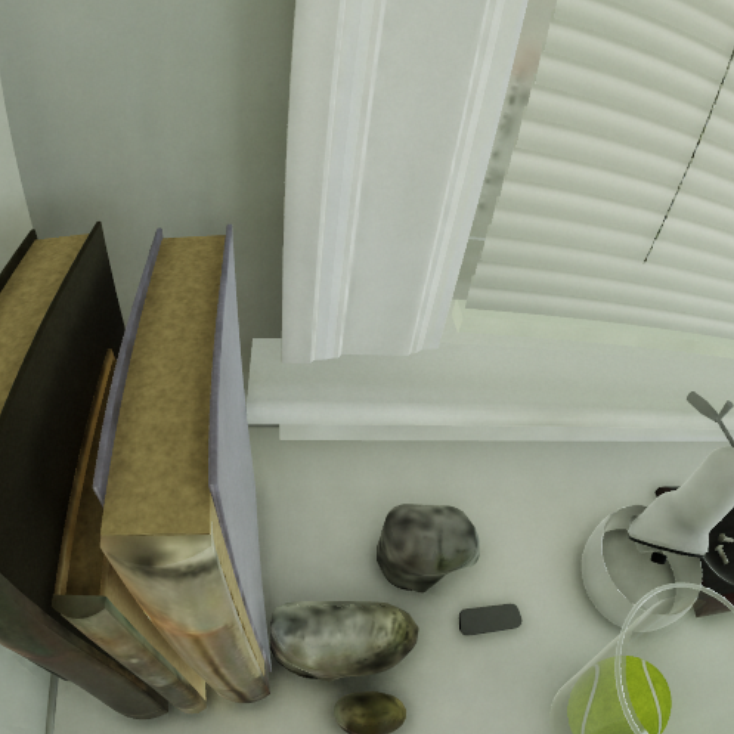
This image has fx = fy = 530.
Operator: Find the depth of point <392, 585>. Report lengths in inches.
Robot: 12.2
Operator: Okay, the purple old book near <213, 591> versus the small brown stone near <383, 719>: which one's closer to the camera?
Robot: purple old book
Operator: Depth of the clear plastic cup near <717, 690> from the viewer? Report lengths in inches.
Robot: 7.6
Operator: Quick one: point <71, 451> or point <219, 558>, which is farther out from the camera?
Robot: point <71, 451>
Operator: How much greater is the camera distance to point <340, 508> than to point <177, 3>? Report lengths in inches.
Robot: 6.3
